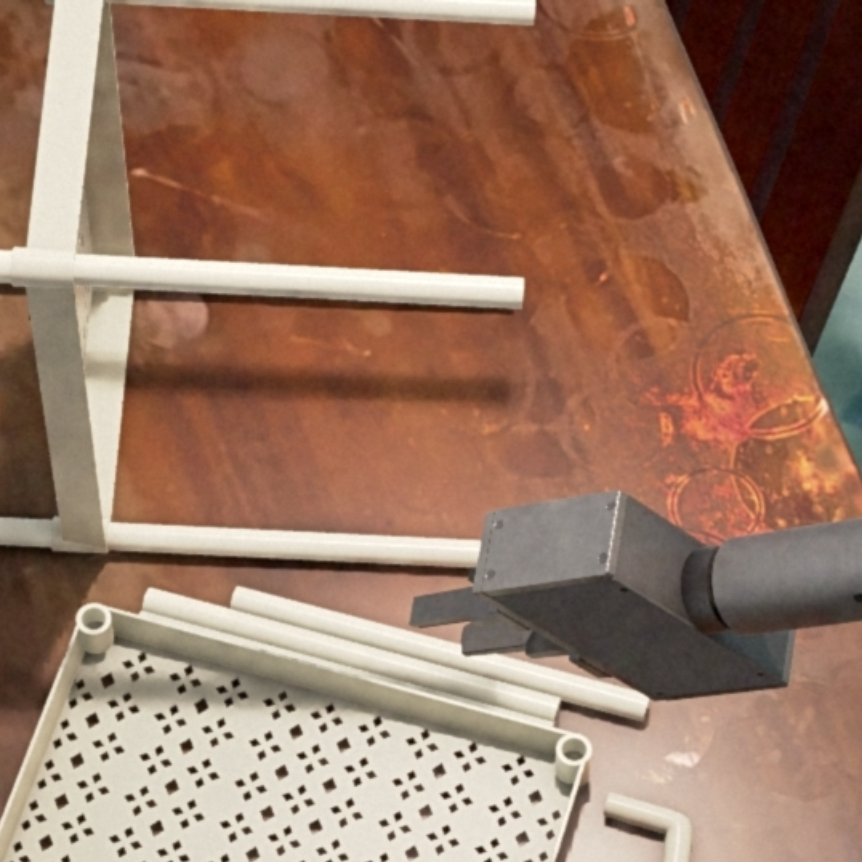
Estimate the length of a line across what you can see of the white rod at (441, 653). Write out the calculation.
Real size ≈ 24.5 cm
Endpoints: (232, 599), (647, 708)
Apparent size = sqrt((647 - 232)^2 + (708 - 599)^2) = 429 px
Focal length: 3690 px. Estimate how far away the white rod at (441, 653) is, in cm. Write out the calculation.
Distance = focal length * real size / apparent size = 3690 * 24.5 / 429 = 210.7 cm
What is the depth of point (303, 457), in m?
2.169
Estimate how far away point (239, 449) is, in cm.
217.1
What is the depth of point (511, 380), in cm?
219.3
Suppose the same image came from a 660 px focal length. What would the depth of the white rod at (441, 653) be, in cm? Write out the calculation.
Distance = focal length * real size / apparent size = 660 * 24.5 / 429 = 37.7 cm
